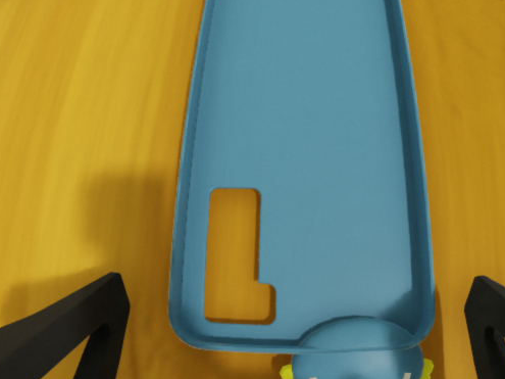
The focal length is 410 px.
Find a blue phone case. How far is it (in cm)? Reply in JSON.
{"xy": [318, 6], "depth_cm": 16.3}
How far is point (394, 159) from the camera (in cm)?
13.7
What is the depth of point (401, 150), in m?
0.14
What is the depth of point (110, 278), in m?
0.10
